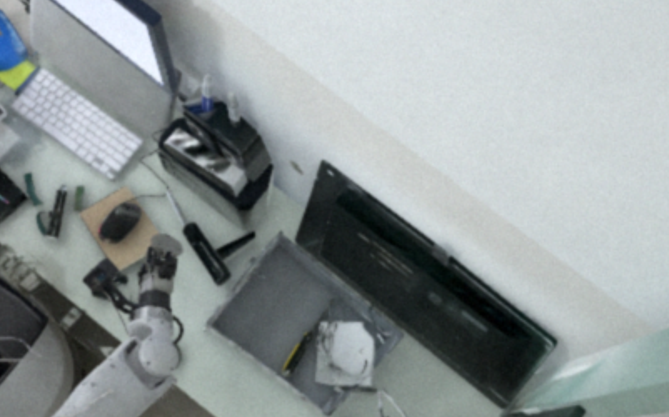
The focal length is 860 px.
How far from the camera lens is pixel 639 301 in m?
1.182

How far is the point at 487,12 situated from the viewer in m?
0.876

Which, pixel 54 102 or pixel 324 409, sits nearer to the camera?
pixel 324 409

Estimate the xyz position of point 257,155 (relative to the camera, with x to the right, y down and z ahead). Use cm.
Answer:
(-15.0, -10.3, 168.4)

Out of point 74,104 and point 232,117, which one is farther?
point 74,104

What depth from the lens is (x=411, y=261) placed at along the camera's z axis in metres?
1.555

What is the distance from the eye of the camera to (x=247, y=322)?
179.5 cm

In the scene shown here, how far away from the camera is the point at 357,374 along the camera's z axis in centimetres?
170.2

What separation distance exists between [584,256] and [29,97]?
1272mm

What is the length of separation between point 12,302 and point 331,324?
3.543ft

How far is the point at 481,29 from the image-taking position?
2.976 feet

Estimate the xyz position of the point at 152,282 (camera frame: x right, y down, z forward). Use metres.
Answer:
(-0.328, 0.134, 1.559)

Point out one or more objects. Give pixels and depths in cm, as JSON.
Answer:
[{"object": "white keyboard", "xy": [92, 130], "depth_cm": 187.6}, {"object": "black monitor", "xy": [503, 351], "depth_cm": 157.3}, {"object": "black cylinder", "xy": [209, 262], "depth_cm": 178.7}, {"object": "grey storage bin", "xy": [272, 309], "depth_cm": 180.7}]

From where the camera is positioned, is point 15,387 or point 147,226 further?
point 15,387

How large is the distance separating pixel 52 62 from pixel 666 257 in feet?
4.607

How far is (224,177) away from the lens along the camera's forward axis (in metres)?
1.676

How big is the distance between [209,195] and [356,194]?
1.244 feet

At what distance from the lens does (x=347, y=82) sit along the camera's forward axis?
1.227 meters
